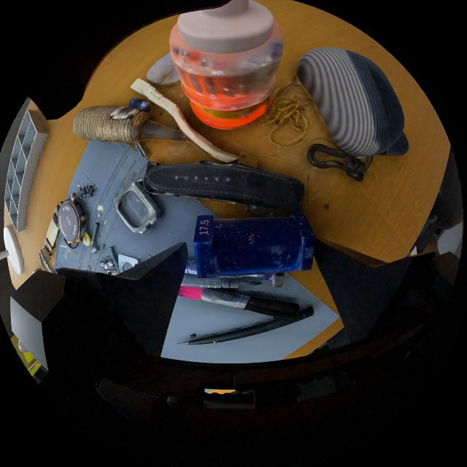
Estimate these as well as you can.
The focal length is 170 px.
Relative to the gripper, how far over to the left or right is the cream strap at pixel (205, 145) in mm?
Answer: Approximately 30 millimetres to the left.
how far left or right do the fingers have to go to be in line with the awl at pixel (104, 118)
(in mm)
Answer: 105 millimetres to the left or so.
How far to the left or right of where the gripper is pointing is the striped rounded pouch at pixel (330, 75) in mm?
Answer: Probably 53 millimetres to the right.
What offset, measured in the gripper's frame, separates the fingertips from the black leather watch strap at pixel (253, 188) in mm?
Answer: The black leather watch strap at pixel (253, 188) is 1 millimetre to the right, 37 millimetres up and 11 millimetres forward.
How far across, left or right, is point (145, 152) from the jaws in mm?
Answer: That's 80 millimetres to the left.
Which horizontal and vertical shift centers the end effector on point (41, 209) in mm?
Answer: About 267 millimetres to the left and 35 millimetres up.
How far apart sideways are the gripper tips and point (239, 144), and in what direction in mm?
Answer: I'd say 8 millimetres to the left.
